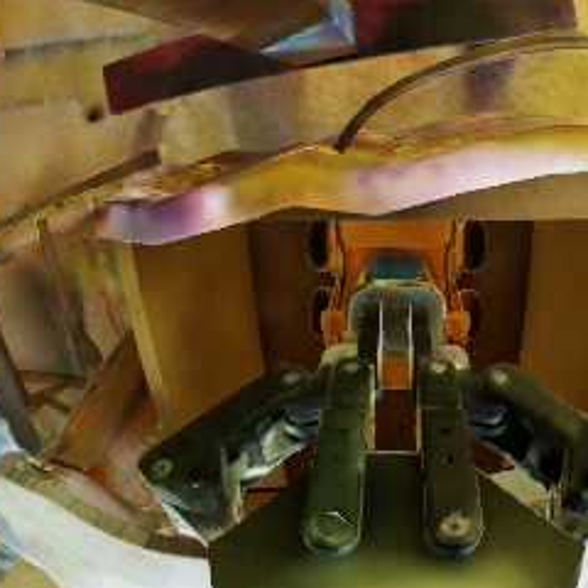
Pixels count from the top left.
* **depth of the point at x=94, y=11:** 624 mm.
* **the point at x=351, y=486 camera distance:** 94 mm.
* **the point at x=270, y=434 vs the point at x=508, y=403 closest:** The point at x=508, y=403.
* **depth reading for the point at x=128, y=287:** 161 mm.
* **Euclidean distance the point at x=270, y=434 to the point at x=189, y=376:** 72 mm.
